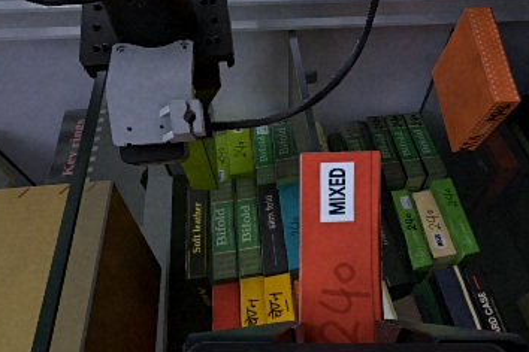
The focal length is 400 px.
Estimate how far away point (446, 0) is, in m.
0.47
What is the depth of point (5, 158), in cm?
58.3
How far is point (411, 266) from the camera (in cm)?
48.0
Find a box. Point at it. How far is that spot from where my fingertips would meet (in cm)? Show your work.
Where the fingertips would meet: at (336, 339), depth ≈ 16.5 cm
Box: at (341, 209), depth ≈ 15.0 cm
Forward = object depth - fingertip depth = 15.0 - 16.5 = -1.5 cm
Right of the fingertips ≈ 0.1 cm
Down from the fingertips ≈ -5.3 cm
Total distance = √(forward² + right² + down²) = √((-1.5)² + 0.1² + (-5.3)²) = 5.5 cm
